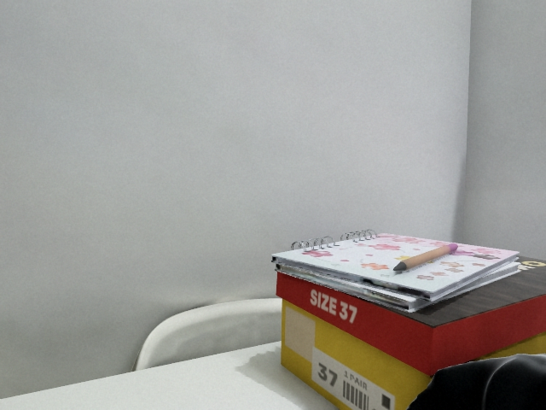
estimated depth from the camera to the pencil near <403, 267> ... 12.9 in.
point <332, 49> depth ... 22.7 in.
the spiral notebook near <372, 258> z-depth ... 15.1 in.
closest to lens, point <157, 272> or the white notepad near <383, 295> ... The white notepad near <383, 295>.
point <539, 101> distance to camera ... 23.6 in.
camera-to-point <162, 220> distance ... 19.1 in.
